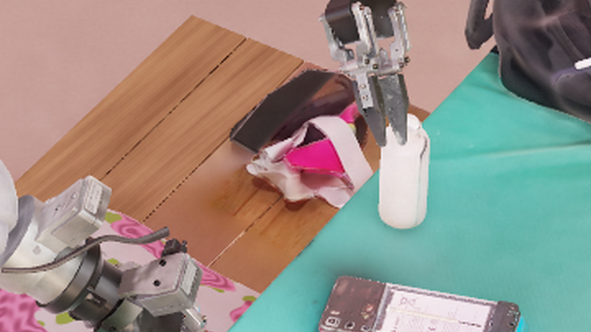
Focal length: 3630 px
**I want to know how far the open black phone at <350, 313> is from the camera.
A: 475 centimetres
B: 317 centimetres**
B: 317 centimetres

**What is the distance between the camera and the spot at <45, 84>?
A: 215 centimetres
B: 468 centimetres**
B: 468 centimetres

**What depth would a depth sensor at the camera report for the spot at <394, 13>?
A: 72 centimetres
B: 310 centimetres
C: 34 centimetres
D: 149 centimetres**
B: 310 centimetres

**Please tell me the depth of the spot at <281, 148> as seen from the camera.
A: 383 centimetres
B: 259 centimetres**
A: 383 centimetres

